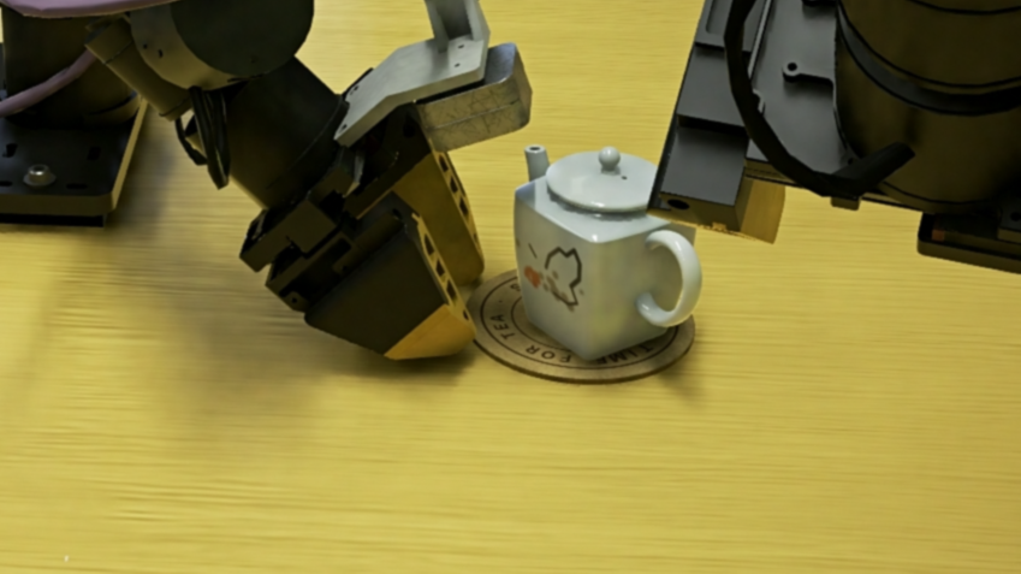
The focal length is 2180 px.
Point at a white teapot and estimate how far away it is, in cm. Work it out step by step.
Location: (568, 295)
Edge pixels: (513, 226), (686, 317)
Span in pixels = sqrt((686 - 513)**2 + (317 - 226)**2) = 195 px
Actual span ~ 8.5 cm
Distance from the camera = focal length * actual span / span in pixels = 2180 * 8.5 / 195 = 95.0 cm
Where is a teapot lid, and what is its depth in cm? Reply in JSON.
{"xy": [570, 179], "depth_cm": 89.7}
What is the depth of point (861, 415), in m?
0.89
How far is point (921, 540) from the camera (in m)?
0.81
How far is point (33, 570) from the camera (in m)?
0.78
